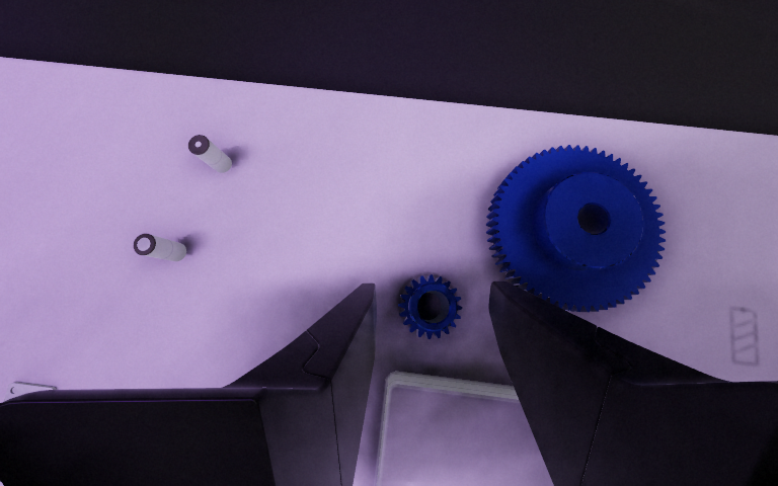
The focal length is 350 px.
Operator: Need the vertical delta between the gripper's pointing axis and point (248, 344) in tool coordinates. I need it in centimetres. Number only. Count up as positive.
Robot: -2.9
Operator: In the gripper's frame of reference, is the large blue gear at (555, 230) up or down from the jaws' axis, and how much? I need it in centimetres. Number only. Count up as positive.
Robot: +1.6
Operator: Sideways and up-down adjustment to point the claw at point (670, 133)? I need it in centimetres. Number only. Use signs: + is right and up.
Robot: +10.2, +4.4
Operator: To aim at point (342, 27), where should the TCP go, across and up or down? I need it in centimetres. Number only. Count right and up as positive.
Robot: -3.5, +8.8
Operator: Would the hand remain short of the large blue gear at (555, 230) following a 0.7 cm forward move along its axis?
Robot: Yes.
Operator: Is 2 cm more than the distance from the fingertips to the small blue gear at (434, 286)?
Robot: Yes.
Operator: how far is the large blue gear at (555, 230) off the gripper centerline, left or right? I need it in centimetres. Number only. Count right as positive.
Robot: +4.2
